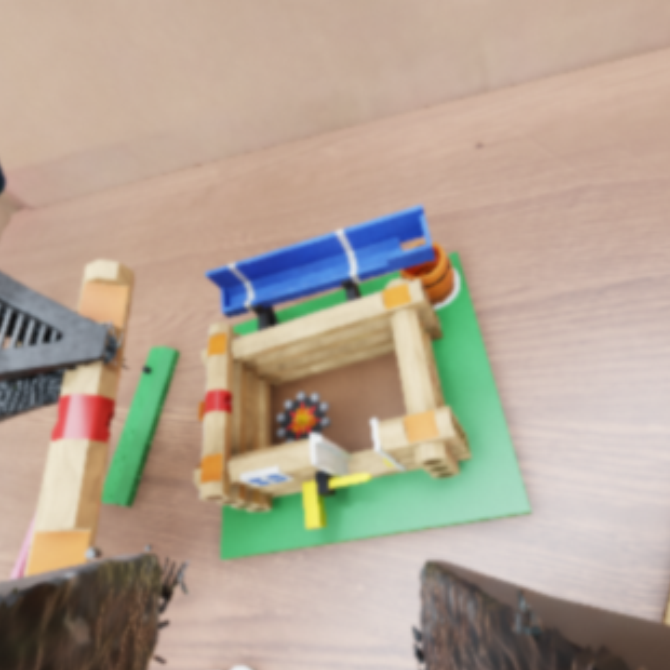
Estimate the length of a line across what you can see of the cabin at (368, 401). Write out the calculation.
Physical size ~ 21.1 cm
Endpoints: (231, 422), (494, 382)
Size in the image = sqrt((494 - 231)**2 + (422 - 382)**2) = 266 px
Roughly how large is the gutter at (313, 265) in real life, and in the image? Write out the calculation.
Physical size ~ 18.7 cm
Endpoints: (220, 293), (430, 231)
Size in the image = sqrt((430 - 220)**2 + (293 - 231)**2) = 219 px
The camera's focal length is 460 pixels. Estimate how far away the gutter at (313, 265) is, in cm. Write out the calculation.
Depth = focal length * physical size / size in the image = 460 * 18.7 / 219 = 39.3 cm
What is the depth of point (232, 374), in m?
0.383
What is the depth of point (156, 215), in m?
0.678
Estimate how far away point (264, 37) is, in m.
0.500
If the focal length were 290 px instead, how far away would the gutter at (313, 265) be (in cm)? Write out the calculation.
Depth = focal length * physical size / size in the image = 290 * 18.7 / 219 = 24.8 cm
